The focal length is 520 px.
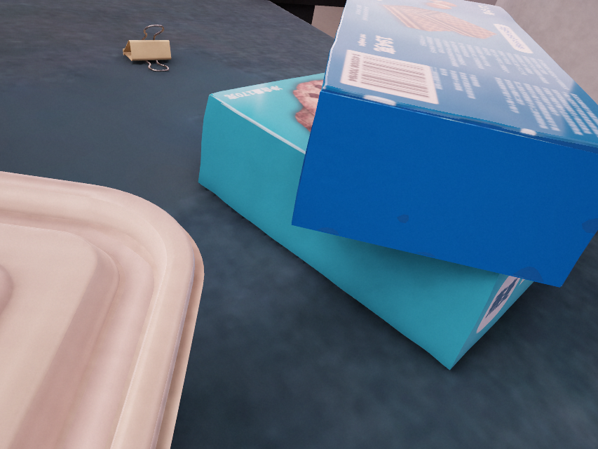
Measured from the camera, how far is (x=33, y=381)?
83 mm

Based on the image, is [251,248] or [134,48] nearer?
[251,248]

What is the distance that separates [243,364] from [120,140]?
0.17 meters

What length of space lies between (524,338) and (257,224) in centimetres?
13.1

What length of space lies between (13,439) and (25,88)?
0.31 m

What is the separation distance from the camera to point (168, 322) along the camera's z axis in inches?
3.83

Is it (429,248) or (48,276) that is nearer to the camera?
(48,276)

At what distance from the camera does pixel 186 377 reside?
0.17 metres

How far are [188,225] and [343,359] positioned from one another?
0.325 feet

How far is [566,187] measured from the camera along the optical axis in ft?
0.49

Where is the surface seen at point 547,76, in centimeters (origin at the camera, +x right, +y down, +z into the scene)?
(9.2, -5.5, 19.1)

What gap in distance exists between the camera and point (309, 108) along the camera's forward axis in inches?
10.01

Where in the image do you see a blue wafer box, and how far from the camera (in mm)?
(507,157), 146 mm

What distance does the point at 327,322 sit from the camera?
20.9cm

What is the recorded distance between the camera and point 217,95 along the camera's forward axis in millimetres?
247

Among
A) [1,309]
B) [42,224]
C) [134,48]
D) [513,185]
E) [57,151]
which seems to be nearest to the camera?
[1,309]

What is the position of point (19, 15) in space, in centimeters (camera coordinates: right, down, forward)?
(-23.7, -17.8, 44.1)

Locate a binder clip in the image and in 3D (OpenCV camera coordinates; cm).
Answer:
(134, 53), at (-12.5, -13.0, 39.5)

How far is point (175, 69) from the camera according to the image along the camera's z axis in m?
0.41
